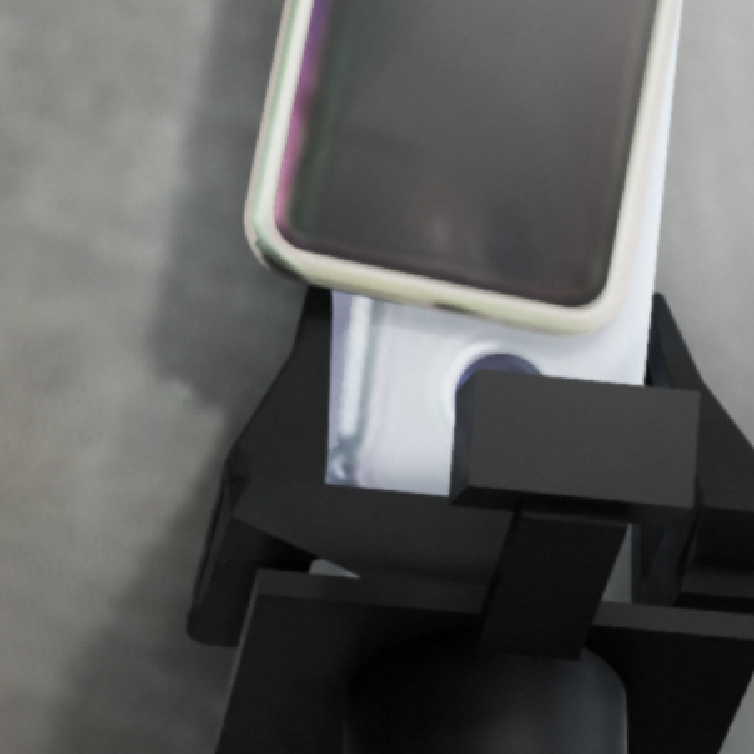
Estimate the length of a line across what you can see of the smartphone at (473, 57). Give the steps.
Physical size ≈ 8.2 cm
Opposite edges: (280, 23), (663, 91)
Size in the image = √((663 − 280)² + (91 − 23)²) = 389 px
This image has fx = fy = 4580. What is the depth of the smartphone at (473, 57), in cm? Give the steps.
Distance from the camera = focal length × physical size / size in the image = 4580 × 8.2 / 389 = 96.5 cm
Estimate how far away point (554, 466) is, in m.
0.844
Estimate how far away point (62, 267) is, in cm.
99.1
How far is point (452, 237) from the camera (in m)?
0.953
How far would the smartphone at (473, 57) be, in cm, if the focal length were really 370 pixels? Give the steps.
Distance from the camera = focal length × physical size / size in the image = 370 × 8.2 / 389 = 7.8 cm
